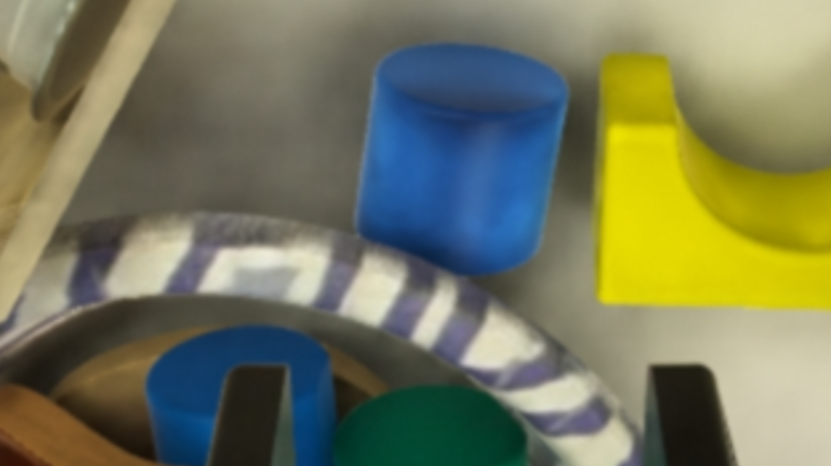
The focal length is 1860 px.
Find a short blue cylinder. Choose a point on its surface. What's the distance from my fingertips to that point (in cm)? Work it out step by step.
Where the fingertips would meet: at (471, 447), depth ≈ 19.4 cm
Short blue cylinder: at (475, 166), depth ≈ 26.8 cm
Ahead = object depth - fingertip depth = 26.8 - 19.4 = 7.4 cm
Right of the fingertips ≈ 0.1 cm
Down from the fingertips ≈ -3.3 cm
Distance = √(ahead² + right² + down²) = √(7.4² + 0.1² + (-3.3)²) = 8.1 cm
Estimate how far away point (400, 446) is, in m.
0.292
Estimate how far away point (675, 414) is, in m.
0.177
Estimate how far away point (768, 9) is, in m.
0.285
